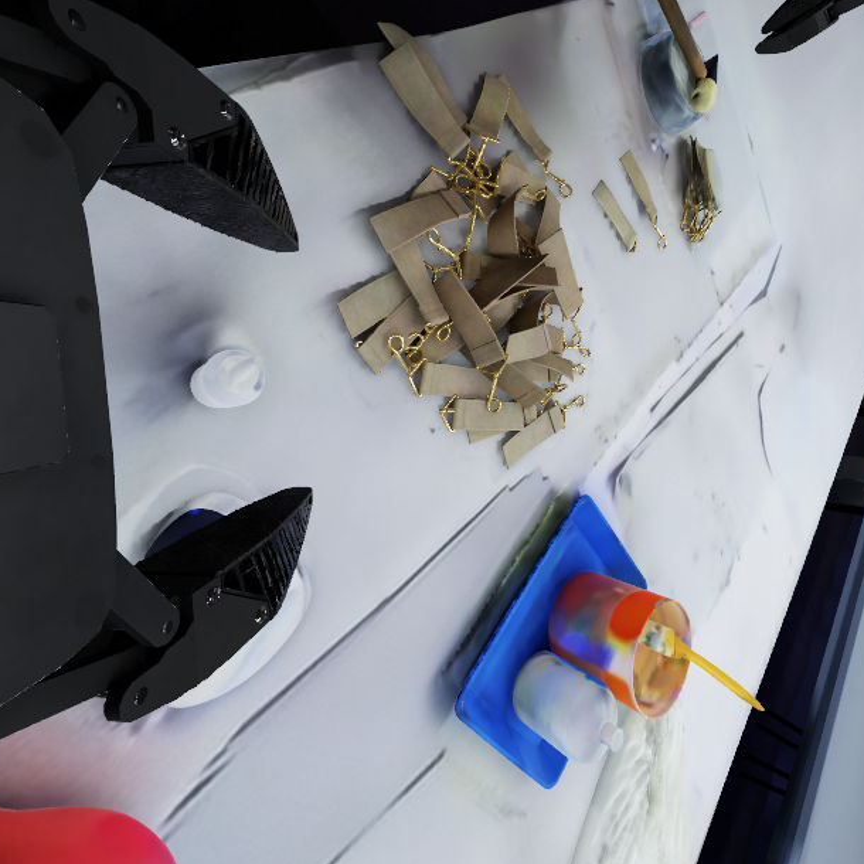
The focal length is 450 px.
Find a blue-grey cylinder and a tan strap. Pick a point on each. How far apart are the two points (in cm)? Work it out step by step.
Blue-grey cylinder: pixel (669, 63), depth ≈ 67.7 cm
Tan strap: pixel (550, 422), depth ≈ 57.2 cm
Gap in the image plane ≈ 57.4 cm
Depth gap = 67.7 - 57.2 = 10.5 cm
Straight-line distance = sqrt(gap in the image plane^2 + depth gap^2) = sqrt(57.4^2 + 10.5^2) = 58.4 cm
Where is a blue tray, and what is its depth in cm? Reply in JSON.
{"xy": [530, 633], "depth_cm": 56.0}
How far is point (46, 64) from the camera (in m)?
0.079
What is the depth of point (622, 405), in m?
0.685
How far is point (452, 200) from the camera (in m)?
0.462
